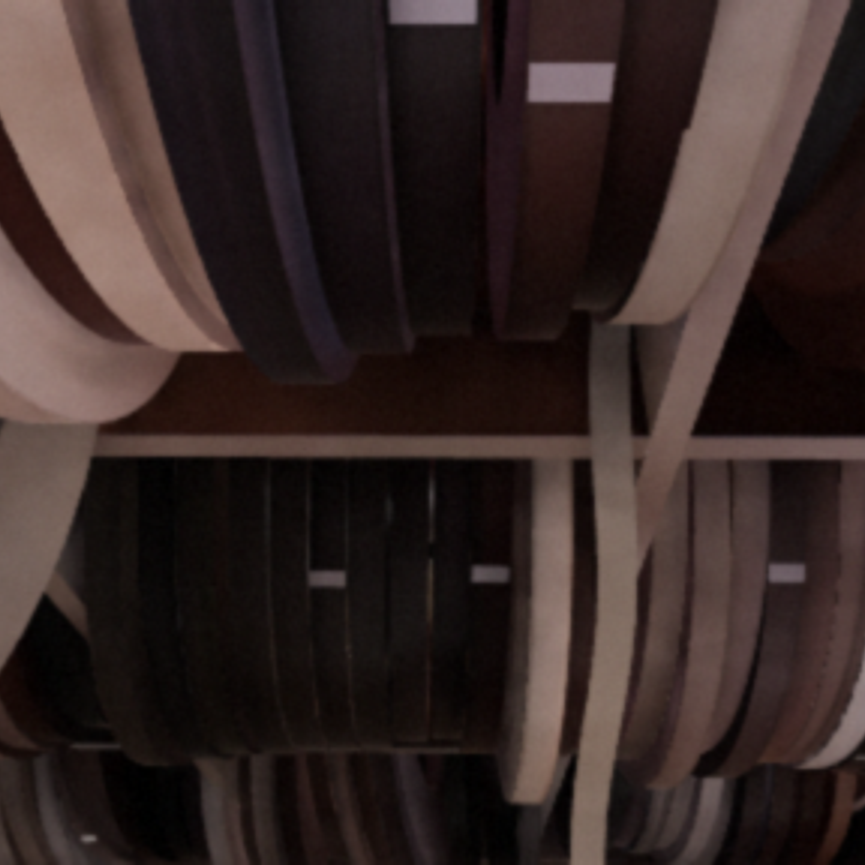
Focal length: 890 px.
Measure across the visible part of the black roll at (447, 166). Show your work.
Real size: about 2.4 cm
Edges: (390, 166), (479, 166)
Size in pixels = 479 - 390 = 89 px
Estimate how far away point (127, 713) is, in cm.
59.0
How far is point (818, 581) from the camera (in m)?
0.56
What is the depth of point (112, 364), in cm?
34.5
